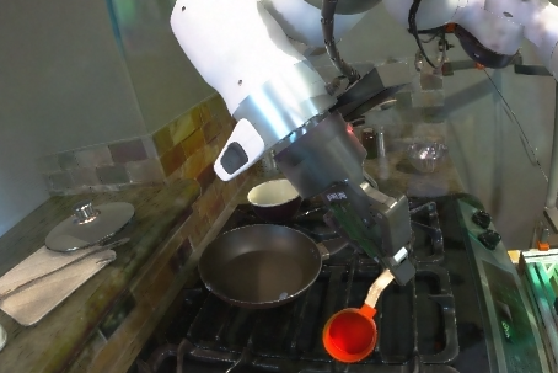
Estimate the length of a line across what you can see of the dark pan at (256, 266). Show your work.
Actual size ≈ 20.1 cm
Edge pixels: (198, 266), (321, 266)
Size in the image = 321 - 198 = 123 px
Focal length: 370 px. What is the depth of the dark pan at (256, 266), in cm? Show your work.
Distance = focal length * actual size / size in the image = 370 * 20.1 / 123 = 60.5 cm
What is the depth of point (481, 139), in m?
1.02
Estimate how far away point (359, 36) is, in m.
0.98
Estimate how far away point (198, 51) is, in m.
0.30
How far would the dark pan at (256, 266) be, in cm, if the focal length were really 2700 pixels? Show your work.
Distance = focal length * actual size / size in the image = 2700 * 20.1 / 123 = 441.2 cm
